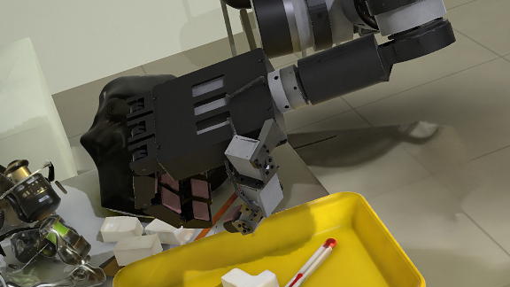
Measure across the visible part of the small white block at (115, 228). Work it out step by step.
True span: about 6.5 cm
Edge pixels: (100, 230), (142, 226)
Span in pixels = sqrt((142 - 100)^2 + (230 - 226)^2) = 42 px
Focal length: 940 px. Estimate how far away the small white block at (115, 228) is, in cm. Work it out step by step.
Distance from the camera = focal length * true span / span in pixels = 940 * 6.5 / 42 = 145.5 cm
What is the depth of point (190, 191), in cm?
108.4
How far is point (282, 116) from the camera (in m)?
0.974
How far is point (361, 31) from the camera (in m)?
1.212
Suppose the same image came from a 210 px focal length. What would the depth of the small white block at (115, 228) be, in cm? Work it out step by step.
Distance from the camera = focal length * true span / span in pixels = 210 * 6.5 / 42 = 32.5 cm
